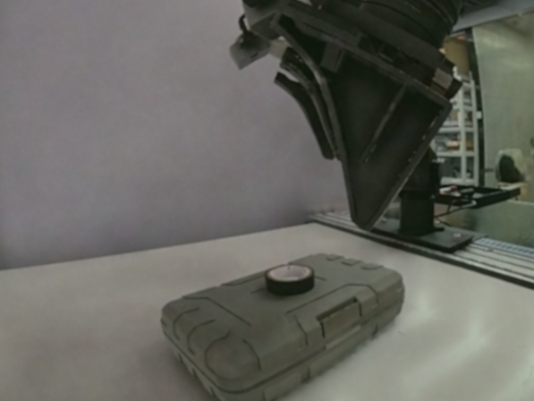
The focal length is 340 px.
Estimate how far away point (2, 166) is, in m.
0.522
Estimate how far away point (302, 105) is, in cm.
38.6
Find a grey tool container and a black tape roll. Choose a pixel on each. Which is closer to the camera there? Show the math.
Grey tool container: pixel (255, 351), depth ≈ 19.0 cm
Black tape roll: pixel (279, 282), depth ≈ 25.8 cm
Compare the depths: 19.0 < 25.8
Answer: grey tool container
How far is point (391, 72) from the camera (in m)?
0.135
